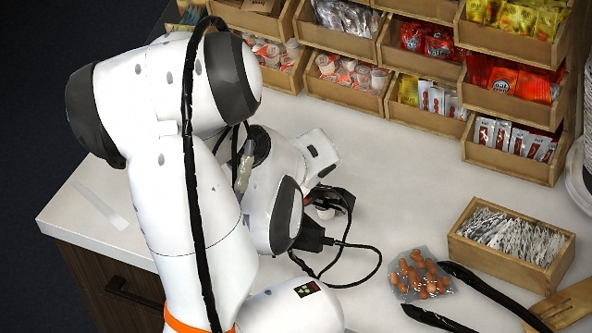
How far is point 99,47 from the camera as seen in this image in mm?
3703

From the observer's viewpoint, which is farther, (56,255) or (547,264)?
(56,255)

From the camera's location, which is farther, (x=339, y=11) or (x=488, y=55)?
(x=339, y=11)

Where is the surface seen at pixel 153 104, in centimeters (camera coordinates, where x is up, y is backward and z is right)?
(6.5, -121.8, -15.2)

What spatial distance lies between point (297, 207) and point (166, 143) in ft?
1.432

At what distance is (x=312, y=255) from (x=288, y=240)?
28.7 cm

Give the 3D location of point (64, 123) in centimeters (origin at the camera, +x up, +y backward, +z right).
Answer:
(13.0, -348.1, -70.3)

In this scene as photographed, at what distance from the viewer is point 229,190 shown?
123.8 cm

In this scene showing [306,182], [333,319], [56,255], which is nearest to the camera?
[333,319]

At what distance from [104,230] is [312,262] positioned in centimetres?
37.6

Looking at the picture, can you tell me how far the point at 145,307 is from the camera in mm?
2092

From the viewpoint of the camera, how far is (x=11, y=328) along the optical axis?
9.752 feet

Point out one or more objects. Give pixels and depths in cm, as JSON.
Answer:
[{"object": "translucent strip", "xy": [115, 216], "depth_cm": 199.2}]

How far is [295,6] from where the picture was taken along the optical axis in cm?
203.0

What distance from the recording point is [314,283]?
136.2 centimetres

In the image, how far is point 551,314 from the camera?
5.635 ft

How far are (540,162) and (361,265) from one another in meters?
0.338

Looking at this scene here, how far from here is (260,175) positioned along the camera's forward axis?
5.118ft
